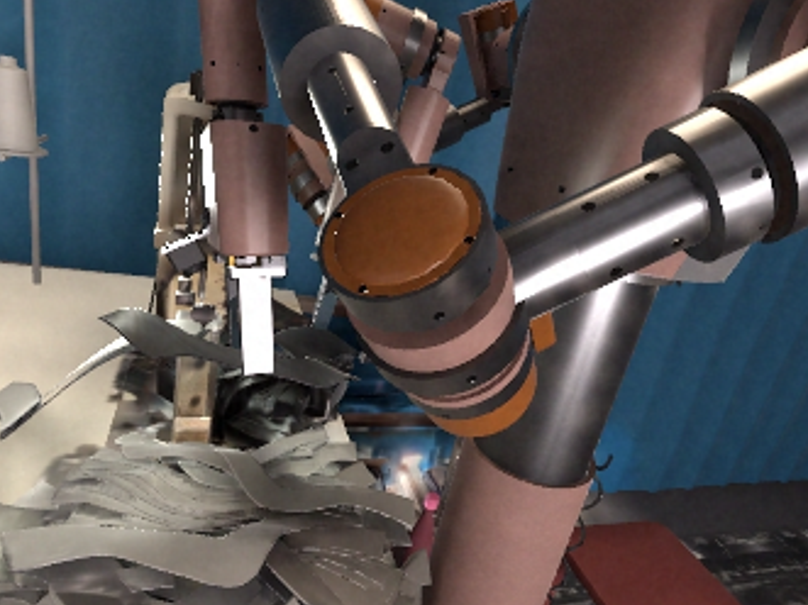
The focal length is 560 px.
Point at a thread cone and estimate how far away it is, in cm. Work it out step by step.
Pixel: (8, 103)
Edge pixels: (10, 56), (10, 150)
Size in pixels = 150 − 56 = 94 px
True size ≈ 12.9 cm
Distance = focal length × true size ÷ size in pixels = 560 × 12.9 ÷ 94 = 76.9 cm
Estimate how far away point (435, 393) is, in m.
0.223
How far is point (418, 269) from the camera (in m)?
0.181
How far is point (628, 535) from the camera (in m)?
1.211
